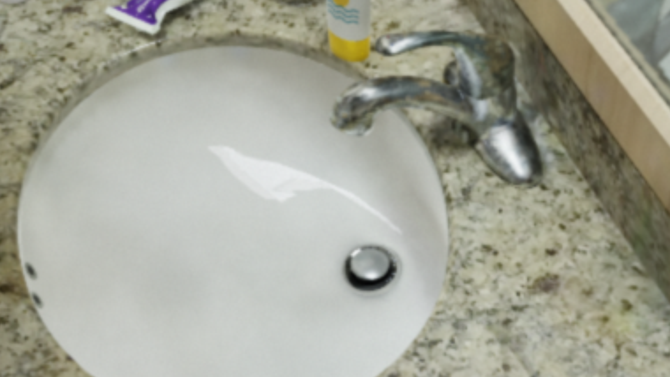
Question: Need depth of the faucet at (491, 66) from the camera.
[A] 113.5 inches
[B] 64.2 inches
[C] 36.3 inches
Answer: C

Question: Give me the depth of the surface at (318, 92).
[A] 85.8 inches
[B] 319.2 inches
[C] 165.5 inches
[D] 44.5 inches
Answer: D

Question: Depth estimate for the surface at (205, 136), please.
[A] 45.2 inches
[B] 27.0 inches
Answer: A

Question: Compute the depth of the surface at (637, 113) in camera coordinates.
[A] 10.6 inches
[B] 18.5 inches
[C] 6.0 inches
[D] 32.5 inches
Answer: D

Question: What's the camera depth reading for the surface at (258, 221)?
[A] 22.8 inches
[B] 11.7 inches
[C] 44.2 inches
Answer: C

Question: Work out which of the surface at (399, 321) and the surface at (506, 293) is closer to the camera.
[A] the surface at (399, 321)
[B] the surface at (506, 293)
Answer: B

